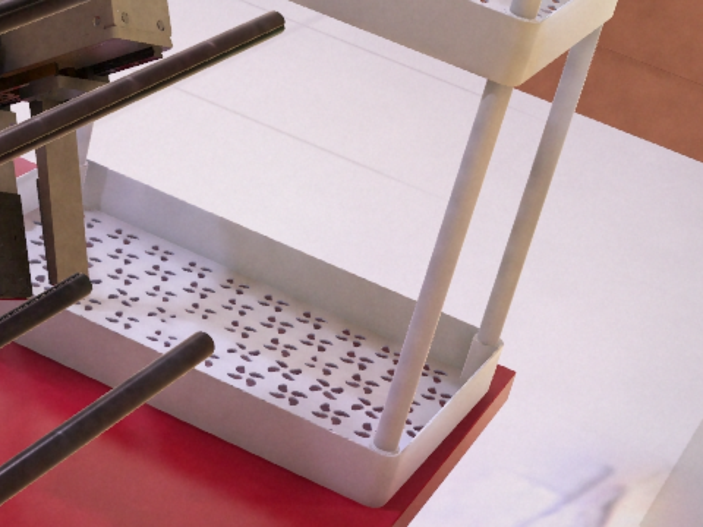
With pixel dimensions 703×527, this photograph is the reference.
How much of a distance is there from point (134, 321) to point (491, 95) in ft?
1.120

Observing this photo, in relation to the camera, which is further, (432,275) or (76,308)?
(76,308)

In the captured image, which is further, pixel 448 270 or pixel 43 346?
pixel 43 346

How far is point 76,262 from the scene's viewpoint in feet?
3.049

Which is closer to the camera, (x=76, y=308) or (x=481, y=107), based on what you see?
(x=481, y=107)

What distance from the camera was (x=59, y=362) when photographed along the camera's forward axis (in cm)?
120.9

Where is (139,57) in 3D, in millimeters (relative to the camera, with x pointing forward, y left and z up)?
(917, 100, 97)

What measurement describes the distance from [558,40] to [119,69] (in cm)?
27.9

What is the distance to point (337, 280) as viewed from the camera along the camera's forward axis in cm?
135.0

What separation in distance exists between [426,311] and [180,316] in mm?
251

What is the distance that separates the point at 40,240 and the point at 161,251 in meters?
0.088

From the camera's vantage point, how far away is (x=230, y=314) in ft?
4.331

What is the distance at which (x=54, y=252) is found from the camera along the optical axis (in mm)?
917

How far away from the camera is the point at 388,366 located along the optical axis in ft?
4.302

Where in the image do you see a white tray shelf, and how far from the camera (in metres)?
[438,27], 1.042 metres

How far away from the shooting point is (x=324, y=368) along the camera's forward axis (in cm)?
128.6

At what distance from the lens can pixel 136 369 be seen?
1.187 metres

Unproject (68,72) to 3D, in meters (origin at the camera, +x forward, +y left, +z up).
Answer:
(0.926, 0.135, 0.091)
